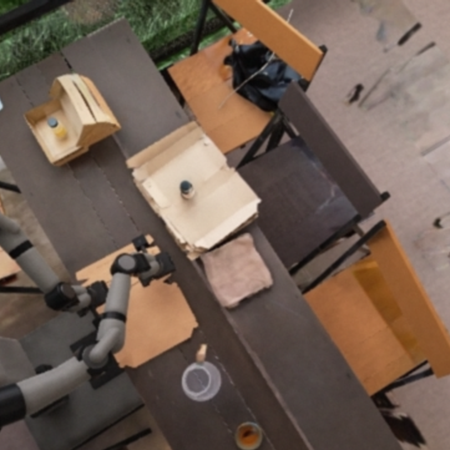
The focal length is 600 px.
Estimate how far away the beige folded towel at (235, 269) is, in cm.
195.5
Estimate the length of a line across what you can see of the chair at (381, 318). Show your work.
Real size ≈ 48.2 cm
Edges: (343, 254), (418, 380)
Size in the image = √((418 - 343)² + (380 - 254)²) = 147 px
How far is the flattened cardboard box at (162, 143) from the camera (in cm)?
200.3
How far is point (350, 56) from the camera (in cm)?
286.1
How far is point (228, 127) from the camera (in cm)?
231.2
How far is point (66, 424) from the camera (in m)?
2.281
